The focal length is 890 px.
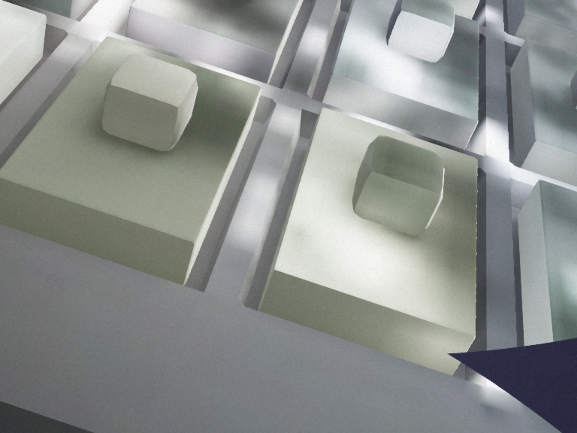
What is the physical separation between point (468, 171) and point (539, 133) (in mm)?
33

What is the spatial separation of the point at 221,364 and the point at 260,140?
7.1 centimetres

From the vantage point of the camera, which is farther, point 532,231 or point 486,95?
point 486,95

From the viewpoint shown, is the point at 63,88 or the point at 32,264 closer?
the point at 32,264

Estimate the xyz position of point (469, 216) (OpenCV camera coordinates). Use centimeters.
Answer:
(3.7, 0.0, 18.5)

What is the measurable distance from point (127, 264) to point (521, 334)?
0.262ft

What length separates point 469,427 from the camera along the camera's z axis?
148mm

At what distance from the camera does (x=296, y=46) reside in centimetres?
24.2

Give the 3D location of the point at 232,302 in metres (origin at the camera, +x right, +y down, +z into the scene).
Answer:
(-0.010, 0.015, 0.155)

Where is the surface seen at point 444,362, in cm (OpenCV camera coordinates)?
(2.8, 2.7, 16.2)

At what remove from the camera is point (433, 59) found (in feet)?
0.770

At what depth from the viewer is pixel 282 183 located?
0.195m

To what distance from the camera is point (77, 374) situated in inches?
5.28

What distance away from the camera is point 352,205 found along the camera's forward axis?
0.176 meters

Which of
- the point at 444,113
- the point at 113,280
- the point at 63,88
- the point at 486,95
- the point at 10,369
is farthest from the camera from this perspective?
the point at 486,95

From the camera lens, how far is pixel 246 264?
0.537ft

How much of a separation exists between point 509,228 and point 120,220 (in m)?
0.088

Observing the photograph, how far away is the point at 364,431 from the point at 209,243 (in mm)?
53

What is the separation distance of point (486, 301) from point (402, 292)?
2.3 centimetres

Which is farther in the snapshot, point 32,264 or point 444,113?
point 444,113

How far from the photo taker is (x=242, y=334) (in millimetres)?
150

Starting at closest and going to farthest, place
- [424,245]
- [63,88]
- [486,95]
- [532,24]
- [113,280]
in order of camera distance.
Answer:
1. [113,280]
2. [424,245]
3. [63,88]
4. [486,95]
5. [532,24]

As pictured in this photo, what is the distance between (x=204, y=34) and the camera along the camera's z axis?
8.54 inches
